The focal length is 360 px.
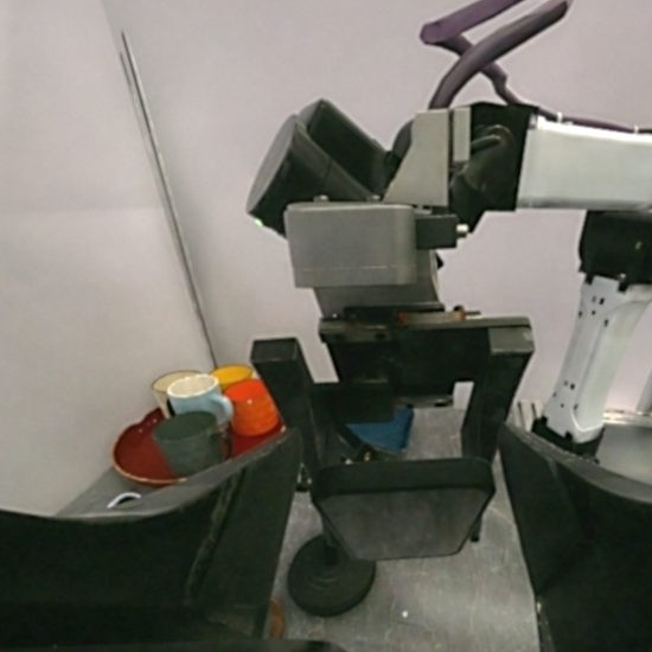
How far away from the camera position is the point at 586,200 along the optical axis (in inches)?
10.90

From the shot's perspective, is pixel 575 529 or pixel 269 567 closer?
pixel 575 529

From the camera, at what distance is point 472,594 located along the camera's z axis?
1.159ft

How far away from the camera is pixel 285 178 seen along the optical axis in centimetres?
20.6

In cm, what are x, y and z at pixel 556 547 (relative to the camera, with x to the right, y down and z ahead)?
(6.3, 6.0, 7.6)

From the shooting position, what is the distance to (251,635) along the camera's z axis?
9.4 centimetres

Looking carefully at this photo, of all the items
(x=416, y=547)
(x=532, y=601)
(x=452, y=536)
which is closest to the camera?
(x=452, y=536)

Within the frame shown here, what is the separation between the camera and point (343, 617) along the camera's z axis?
36.6cm

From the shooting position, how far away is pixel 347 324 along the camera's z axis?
18.0 cm

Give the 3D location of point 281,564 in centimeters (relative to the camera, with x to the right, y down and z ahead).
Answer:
(-5.0, 32.3, 45.0)

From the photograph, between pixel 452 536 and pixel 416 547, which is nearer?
pixel 452 536

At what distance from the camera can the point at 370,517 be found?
0.151 m

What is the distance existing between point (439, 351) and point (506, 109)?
0.158 m

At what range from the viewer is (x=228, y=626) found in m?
0.084

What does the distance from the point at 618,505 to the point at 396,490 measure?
0.261 feet

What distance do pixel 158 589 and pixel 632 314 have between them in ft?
1.485

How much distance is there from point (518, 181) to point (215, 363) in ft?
2.831
